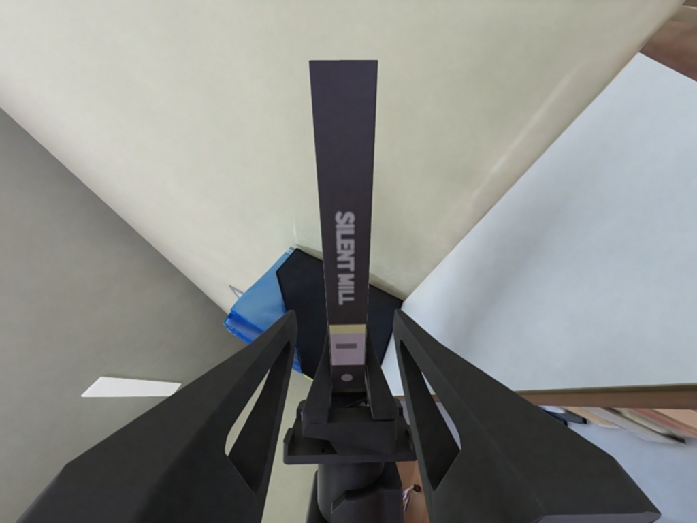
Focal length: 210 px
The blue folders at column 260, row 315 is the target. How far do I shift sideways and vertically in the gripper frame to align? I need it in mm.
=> Move the gripper 191mm left and 248mm down.
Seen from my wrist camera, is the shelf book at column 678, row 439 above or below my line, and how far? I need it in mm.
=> That's 205mm down, gripper frame.
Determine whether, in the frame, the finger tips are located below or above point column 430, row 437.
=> In the frame, the finger tips are above point column 430, row 437.
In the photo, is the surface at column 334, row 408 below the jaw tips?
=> Yes.
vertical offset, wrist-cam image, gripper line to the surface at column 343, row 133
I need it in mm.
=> Moving 84mm up aligns it.
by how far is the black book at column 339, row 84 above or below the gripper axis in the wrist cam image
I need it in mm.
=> It's 101mm up.
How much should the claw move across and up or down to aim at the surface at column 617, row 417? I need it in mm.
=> The offset is 323mm right and 203mm down.
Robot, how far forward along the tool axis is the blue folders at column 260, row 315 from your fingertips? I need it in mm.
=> Approx. 260mm.
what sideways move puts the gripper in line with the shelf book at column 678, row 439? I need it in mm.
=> That's 370mm right.
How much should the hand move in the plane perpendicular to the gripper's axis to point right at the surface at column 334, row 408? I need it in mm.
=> Slide 10mm left and 110mm down.
